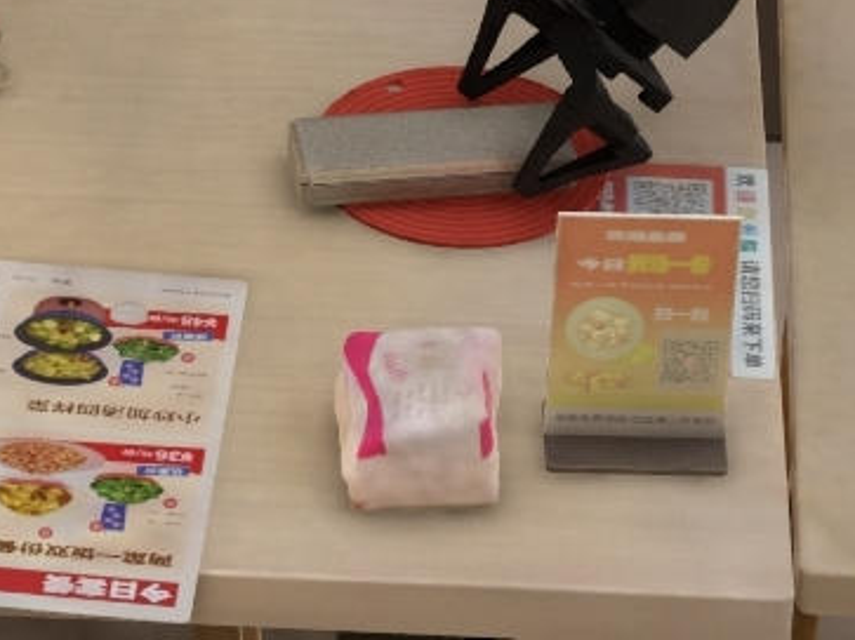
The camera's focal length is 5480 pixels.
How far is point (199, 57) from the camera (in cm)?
334.7
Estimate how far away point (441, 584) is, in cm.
294.5
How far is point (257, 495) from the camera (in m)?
3.00
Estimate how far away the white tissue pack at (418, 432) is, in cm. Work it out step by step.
Real size ~ 10.5 cm
Edges: (418, 329), (418, 510)
Size in the image = 510 - 329 = 181 px
Depth = focal length * real size / size in the image = 5480 * 10.5 / 181 = 317.9 cm
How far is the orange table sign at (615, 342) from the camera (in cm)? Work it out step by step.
Real size ~ 9.9 cm
Edges: (549, 338), (729, 349)
Size in the image = sqrt((729 - 549)**2 + (349 - 338)**2) = 180 px
Depth = focal length * real size / size in the image = 5480 * 9.9 / 180 = 301.4 cm
